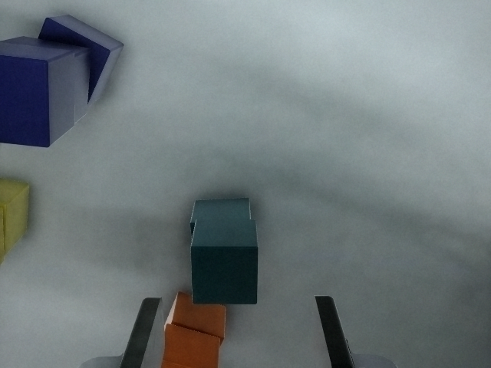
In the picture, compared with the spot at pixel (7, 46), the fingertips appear lower.
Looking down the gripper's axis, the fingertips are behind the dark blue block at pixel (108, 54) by 46mm.
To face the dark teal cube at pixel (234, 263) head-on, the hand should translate 2mm to the left and 9mm up.
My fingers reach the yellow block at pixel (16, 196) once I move 97mm to the left, 22mm up and 56mm forward.
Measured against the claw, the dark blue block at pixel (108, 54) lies left.
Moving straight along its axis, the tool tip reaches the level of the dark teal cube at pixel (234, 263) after 21mm.
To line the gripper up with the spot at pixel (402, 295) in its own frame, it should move 82mm to the right and 39mm down.
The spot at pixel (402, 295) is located 117mm from the end effector's fingertips.
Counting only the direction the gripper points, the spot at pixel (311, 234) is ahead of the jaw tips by 73mm.
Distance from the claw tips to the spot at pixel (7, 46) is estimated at 114mm.
